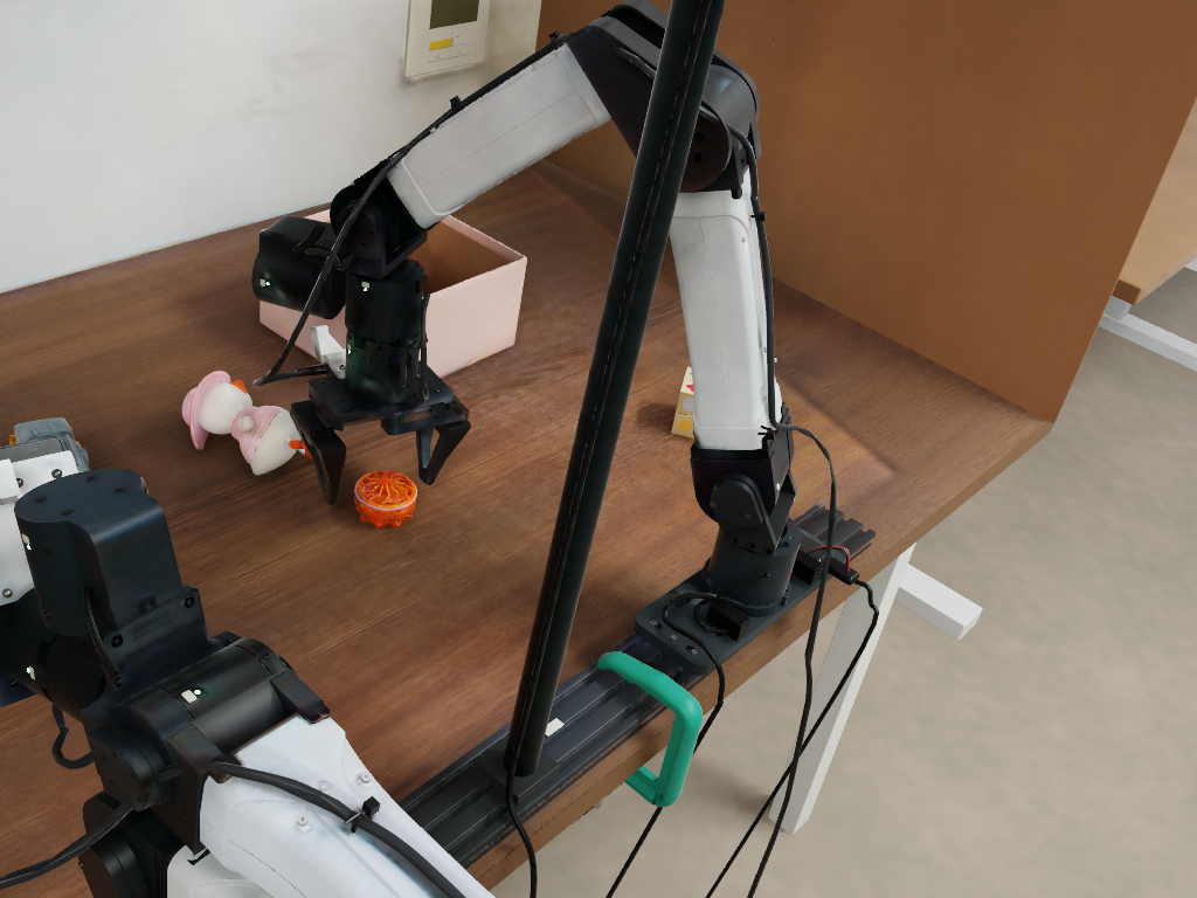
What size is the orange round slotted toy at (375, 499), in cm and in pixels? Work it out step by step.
True size ~ 5.1 cm
Edge pixels: (354, 499), (415, 499)
Size in the image = 415 - 354 = 61 px
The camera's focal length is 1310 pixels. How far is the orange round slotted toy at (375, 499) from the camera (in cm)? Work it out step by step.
Distance = focal length * true size / size in the image = 1310 * 5.1 / 61 = 109.5 cm
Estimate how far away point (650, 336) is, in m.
1.430
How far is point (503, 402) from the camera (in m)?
1.277
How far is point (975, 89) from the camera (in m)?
1.342
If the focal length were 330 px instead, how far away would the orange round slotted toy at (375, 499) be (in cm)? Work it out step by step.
Distance = focal length * true size / size in the image = 330 * 5.1 / 61 = 27.6 cm
